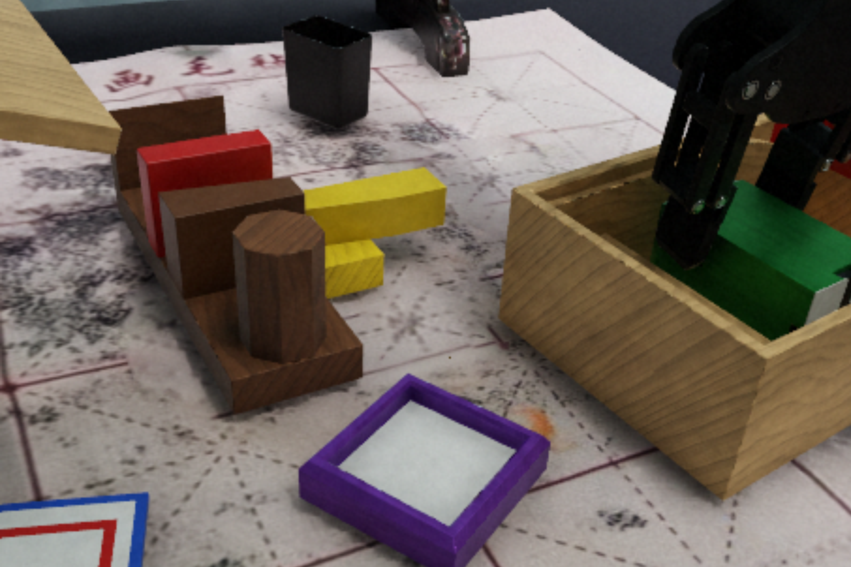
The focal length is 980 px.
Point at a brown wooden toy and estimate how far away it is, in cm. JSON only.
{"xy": [269, 278], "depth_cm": 27.5}
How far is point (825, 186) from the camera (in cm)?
39.7
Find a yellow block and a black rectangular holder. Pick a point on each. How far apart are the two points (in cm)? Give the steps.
Yellow block: at (402, 198), depth ~ 35.0 cm
Black rectangular holder: at (344, 77), depth ~ 43.8 cm
Difference in the image plane ~ 7.3 cm
Depth difference = 43.8 - 35.0 = 8.8 cm
Straight-line distance = sqrt(difference in the image plane**2 + depth difference**2) = sqrt(7.3**2 + 8.8**2) = 11.4 cm
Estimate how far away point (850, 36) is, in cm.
27.3
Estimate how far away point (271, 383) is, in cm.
29.3
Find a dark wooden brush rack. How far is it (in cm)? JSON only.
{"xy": [397, 4], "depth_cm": 56.5}
